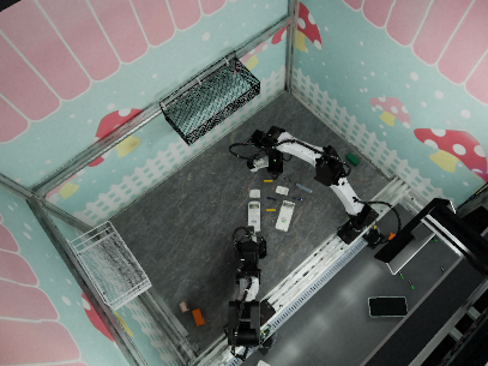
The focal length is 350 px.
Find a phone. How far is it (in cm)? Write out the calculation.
Location: (378, 309)
Edge pixels: (368, 306), (407, 306)
Size in pixels = 407 − 368 = 39 px
Actual size ≈ 15.7 cm
Distance from the camera = focal length × actual size ÷ size in pixels = 350 × 15.7 ÷ 39 = 140.9 cm
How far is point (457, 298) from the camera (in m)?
0.535
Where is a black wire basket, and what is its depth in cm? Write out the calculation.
Location: (257, 90)
Edge pixels: (171, 126), (248, 69)
Size in pixels = √((248 − 171)² + (126 − 69)²) = 96 px
Actual size ≈ 38.1 cm
Distance from the camera = focal length × actual size ÷ size in pixels = 350 × 38.1 ÷ 96 = 138.9 cm
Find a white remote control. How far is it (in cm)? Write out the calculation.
Location: (281, 221)
Edge pixels: (280, 230), (289, 201)
Size in pixels = √((289 − 280)² + (230 − 201)²) = 30 px
Actual size ≈ 13.9 cm
Distance from the camera = focal length × actual size ÷ size in pixels = 350 × 13.9 ÷ 30 = 162.2 cm
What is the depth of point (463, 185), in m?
1.326
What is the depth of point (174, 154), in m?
1.623
